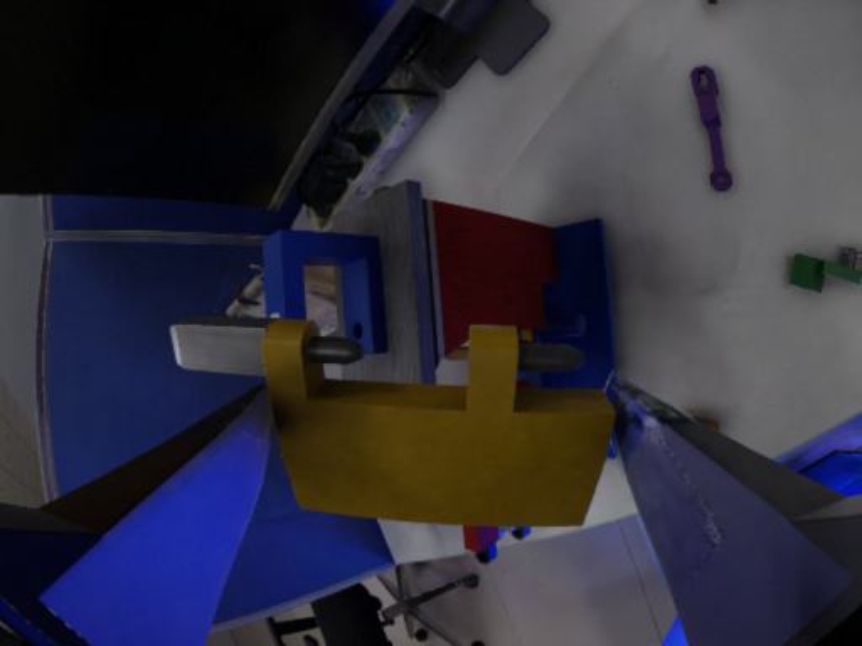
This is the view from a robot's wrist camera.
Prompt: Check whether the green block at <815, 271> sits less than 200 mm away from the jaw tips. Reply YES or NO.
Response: NO

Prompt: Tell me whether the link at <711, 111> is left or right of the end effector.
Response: Right, judging by the image.

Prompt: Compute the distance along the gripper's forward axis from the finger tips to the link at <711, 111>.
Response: About 0.195 m, forward only.

